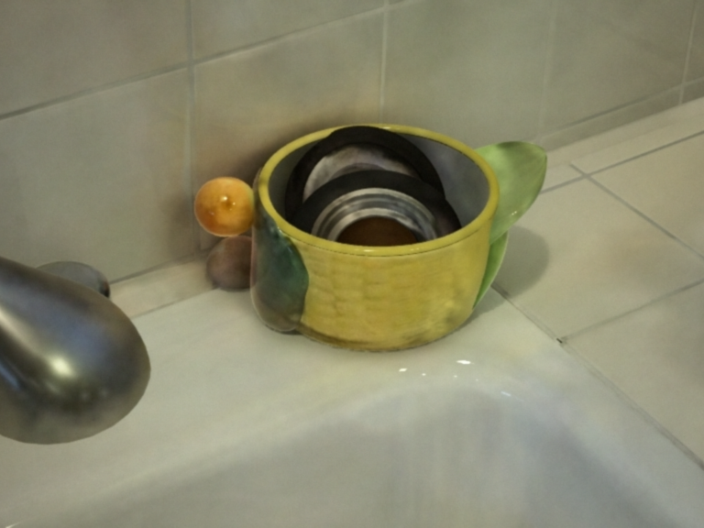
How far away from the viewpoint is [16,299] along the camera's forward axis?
45.9 centimetres

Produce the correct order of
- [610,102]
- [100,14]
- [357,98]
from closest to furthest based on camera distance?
1. [100,14]
2. [357,98]
3. [610,102]

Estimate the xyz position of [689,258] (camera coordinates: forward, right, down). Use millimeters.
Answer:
(816, 180, -3)

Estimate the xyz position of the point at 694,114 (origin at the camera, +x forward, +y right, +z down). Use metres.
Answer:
(0.937, 0.209, -0.092)

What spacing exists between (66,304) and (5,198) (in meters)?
0.26

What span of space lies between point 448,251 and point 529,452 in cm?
11.0

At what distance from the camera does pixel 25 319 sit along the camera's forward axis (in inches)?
17.97

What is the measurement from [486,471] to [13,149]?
277mm

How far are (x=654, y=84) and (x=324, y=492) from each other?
1.103 ft

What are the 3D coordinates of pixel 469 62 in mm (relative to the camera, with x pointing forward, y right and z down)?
(823, 63, -108)

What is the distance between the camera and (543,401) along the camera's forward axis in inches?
28.59

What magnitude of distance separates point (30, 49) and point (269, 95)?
0.13m

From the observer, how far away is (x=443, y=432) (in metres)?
0.76

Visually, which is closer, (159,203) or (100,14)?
(100,14)

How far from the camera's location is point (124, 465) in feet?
2.24

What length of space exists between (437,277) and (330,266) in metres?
0.05

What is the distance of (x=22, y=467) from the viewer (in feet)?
2.22

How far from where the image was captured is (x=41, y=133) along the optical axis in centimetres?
70.4

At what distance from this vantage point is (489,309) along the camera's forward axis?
775mm

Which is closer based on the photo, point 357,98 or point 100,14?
point 100,14

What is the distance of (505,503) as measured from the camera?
0.77m

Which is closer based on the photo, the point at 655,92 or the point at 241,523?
the point at 241,523

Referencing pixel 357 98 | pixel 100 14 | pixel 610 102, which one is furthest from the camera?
pixel 610 102
